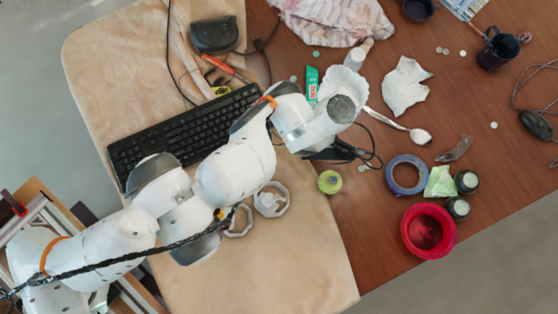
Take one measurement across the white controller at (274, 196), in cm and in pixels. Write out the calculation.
Physical size ~ 9.4 cm
Edges: (259, 212), (284, 187)
Apparent size = sqrt((284 - 259)**2 + (212 - 187)**2) = 35 px
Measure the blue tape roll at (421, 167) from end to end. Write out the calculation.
Physical size ~ 11.6 cm
Edges: (387, 184), (425, 165)
Apparent size = sqrt((425 - 387)**2 + (184 - 165)**2) = 42 px
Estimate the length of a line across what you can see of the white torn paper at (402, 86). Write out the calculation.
Physical size ~ 12.1 cm
Edges: (387, 74), (421, 101)
Apparent size = sqrt((421 - 387)**2 + (101 - 74)**2) = 43 px
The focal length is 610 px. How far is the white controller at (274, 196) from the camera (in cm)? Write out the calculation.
Distance from the camera = focal length * physical size / apparent size = 610 * 9.4 / 35 = 163.8 cm
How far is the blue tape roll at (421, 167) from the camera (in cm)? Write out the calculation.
Distance from the camera = focal length * physical size / apparent size = 610 * 11.6 / 42 = 168.5 cm
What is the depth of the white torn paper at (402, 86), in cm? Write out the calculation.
Distance from the camera = focal length * physical size / apparent size = 610 * 12.1 / 43 = 171.7 cm
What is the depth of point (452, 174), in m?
1.686
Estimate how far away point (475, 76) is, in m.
1.769
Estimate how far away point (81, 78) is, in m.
1.723
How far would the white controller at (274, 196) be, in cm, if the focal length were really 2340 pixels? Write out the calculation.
Distance from the camera = focal length * physical size / apparent size = 2340 * 9.4 / 35 = 628.5 cm
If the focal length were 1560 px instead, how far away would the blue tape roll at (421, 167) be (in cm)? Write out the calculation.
Distance from the camera = focal length * physical size / apparent size = 1560 * 11.6 / 42 = 430.9 cm
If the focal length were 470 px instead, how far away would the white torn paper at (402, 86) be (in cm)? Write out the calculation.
Distance from the camera = focal length * physical size / apparent size = 470 * 12.1 / 43 = 132.3 cm
